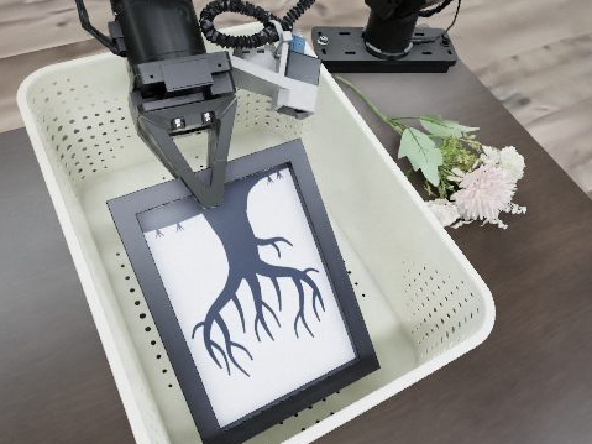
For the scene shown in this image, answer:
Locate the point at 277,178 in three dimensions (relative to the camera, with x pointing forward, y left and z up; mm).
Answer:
(424, 14, 35)

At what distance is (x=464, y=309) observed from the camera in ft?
1.324

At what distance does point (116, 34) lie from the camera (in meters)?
0.378

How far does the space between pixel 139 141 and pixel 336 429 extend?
1.131ft

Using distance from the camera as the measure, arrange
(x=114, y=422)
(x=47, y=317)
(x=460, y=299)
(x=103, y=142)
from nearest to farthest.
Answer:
(x=460, y=299)
(x=114, y=422)
(x=47, y=317)
(x=103, y=142)

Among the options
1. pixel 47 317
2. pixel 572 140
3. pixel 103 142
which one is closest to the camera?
pixel 47 317

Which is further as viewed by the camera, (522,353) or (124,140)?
(124,140)

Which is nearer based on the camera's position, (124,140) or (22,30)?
(124,140)

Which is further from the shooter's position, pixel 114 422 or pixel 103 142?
pixel 103 142

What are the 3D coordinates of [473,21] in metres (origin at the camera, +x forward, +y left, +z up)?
(2.066, -0.717, 0.806)

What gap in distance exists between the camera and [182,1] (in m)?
0.377

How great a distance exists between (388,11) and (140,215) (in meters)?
0.410

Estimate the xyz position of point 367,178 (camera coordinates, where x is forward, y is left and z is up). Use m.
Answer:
(0.474, -0.066, 0.039)

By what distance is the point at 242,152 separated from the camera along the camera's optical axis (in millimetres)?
609

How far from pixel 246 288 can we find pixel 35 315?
0.213m

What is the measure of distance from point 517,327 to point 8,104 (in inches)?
62.58

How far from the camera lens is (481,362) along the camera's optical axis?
0.503 m

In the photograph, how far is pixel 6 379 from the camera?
1.506ft

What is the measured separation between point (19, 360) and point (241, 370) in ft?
0.667

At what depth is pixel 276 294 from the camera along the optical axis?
1.383ft

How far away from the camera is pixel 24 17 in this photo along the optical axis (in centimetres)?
181.6

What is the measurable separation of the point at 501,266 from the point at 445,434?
0.650ft

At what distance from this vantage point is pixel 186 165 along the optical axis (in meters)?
0.382
